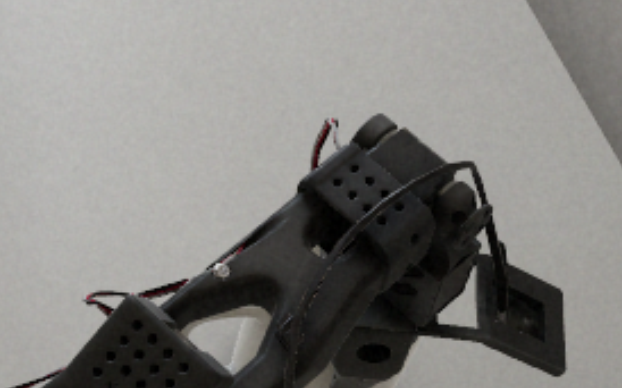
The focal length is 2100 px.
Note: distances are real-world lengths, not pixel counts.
The direct distance between the spot at pixel (282,321) and the spot at pixel (493,41) works out to 0.507 m.
The spot at pixel (123,200) appears at a camera distance of 1.124 m.
Looking at the spot at pixel (185,212) and the spot at pixel (282,321), the one further back is the spot at pixel (185,212).
As the crow flies, the spot at pixel (248,91) to the spot at pixel (185,212) is 0.104 m.
In camera coordinates, the spot at pixel (493,41) has a depth of 1.285 m.
